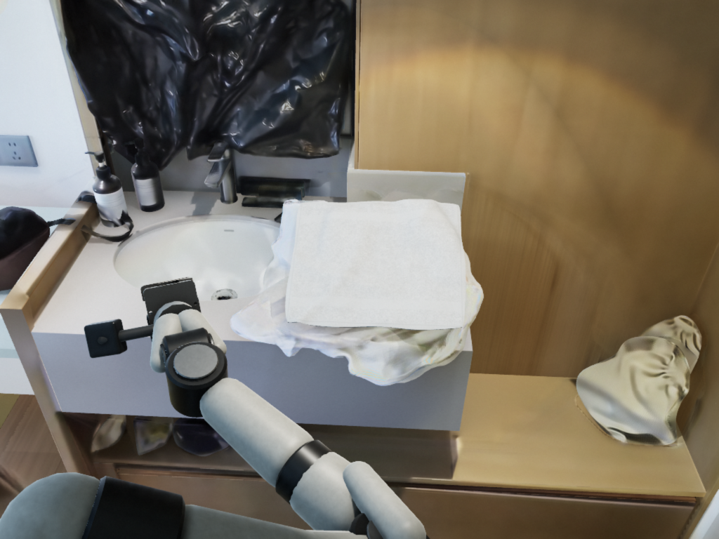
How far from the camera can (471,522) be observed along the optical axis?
1.63m

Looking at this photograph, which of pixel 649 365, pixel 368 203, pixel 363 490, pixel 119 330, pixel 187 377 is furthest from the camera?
pixel 649 365

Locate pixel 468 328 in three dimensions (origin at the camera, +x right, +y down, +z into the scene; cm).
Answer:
(19.9, 10.7, 121.7)

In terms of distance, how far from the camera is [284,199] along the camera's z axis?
1602mm

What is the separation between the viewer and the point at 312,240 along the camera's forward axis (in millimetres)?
1254

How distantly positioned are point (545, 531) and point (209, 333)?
3.961ft

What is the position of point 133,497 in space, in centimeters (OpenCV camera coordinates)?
(-15.7, 15.9, 46.3)

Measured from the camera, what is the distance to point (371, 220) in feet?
4.16

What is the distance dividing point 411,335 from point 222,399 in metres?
0.54

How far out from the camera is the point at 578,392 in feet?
5.43

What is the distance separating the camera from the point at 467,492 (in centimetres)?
155.6

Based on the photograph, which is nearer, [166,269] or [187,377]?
[187,377]

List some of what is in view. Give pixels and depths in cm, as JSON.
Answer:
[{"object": "white hand towel", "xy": [397, 262], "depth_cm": 122.0}, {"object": "off-white cloth", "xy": [623, 384], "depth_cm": 157.1}, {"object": "dark tray", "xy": [252, 184], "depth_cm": 161.4}, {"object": "dark elongated slab", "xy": [263, 204], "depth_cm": 158.6}, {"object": "dark pump bottle", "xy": [107, 195], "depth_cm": 146.2}]

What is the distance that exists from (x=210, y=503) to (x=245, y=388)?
1069 mm

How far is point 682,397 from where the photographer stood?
1527 millimetres

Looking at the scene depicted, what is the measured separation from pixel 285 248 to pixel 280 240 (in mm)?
40

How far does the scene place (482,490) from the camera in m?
1.55
